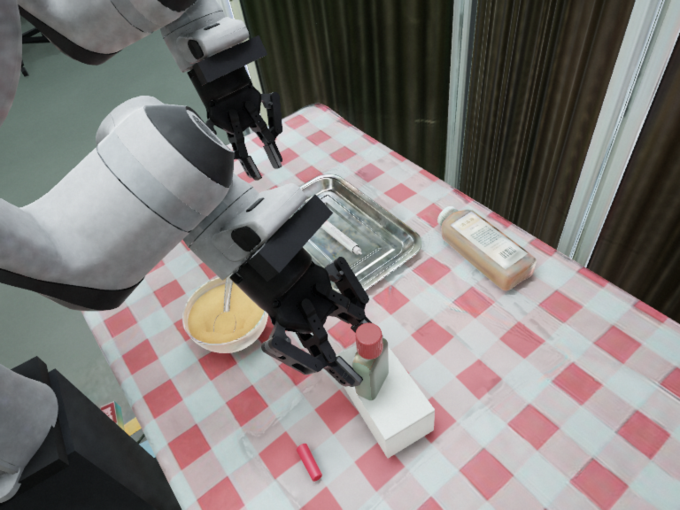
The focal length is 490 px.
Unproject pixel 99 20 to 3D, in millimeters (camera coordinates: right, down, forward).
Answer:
(-266, -259, 540)

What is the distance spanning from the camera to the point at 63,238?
345 mm

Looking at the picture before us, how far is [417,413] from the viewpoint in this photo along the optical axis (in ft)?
1.719

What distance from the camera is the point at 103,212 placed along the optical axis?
34.8 centimetres

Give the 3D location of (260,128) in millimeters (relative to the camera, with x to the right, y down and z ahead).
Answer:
(-114, -182, 705)

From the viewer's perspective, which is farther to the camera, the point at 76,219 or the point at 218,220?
the point at 218,220

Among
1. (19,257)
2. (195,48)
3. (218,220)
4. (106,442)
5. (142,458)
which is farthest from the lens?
(142,458)

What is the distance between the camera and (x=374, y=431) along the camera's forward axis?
55.2 cm

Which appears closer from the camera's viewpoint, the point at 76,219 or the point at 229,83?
the point at 76,219

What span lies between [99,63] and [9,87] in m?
0.475

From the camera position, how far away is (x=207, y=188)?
1.216ft

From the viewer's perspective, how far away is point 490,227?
718 millimetres

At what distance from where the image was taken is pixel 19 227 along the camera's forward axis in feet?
0.999

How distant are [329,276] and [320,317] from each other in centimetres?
5.6

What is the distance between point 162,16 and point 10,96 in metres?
0.411

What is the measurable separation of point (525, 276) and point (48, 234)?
57.6 cm

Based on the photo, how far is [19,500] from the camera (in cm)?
60.3
